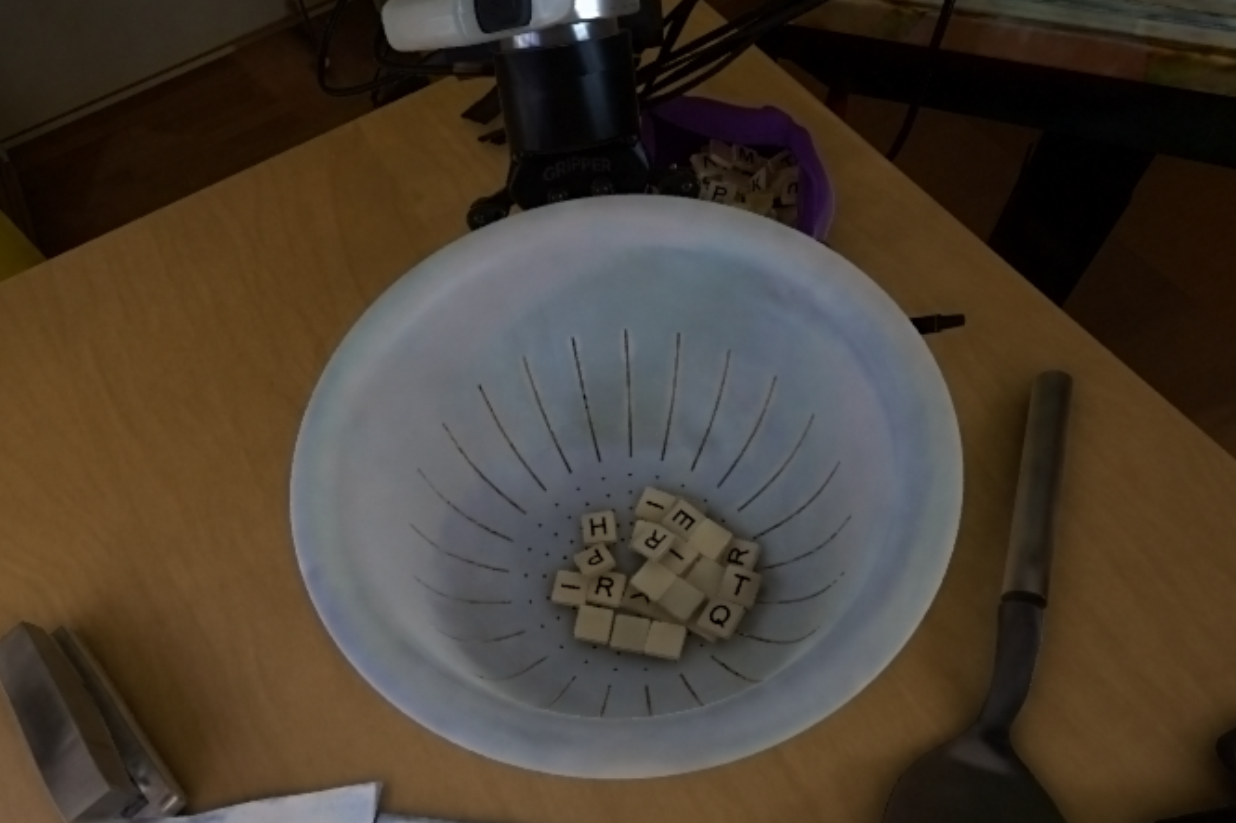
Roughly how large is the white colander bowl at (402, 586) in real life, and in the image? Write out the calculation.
Physical span: about 26.1 cm
Edge pixels: (289, 486), (962, 486)
Apparent span = 962 - 289 = 673 px
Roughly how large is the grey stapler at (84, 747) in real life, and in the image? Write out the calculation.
Physical span: about 12.6 cm
Edge pixels: (9, 631), (130, 817)
Apparent span = sqrt((130 - 9)^2 + (817 - 631)^2) = 222 px
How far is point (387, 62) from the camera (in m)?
0.444
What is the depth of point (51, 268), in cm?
62.6
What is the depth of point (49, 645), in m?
0.445
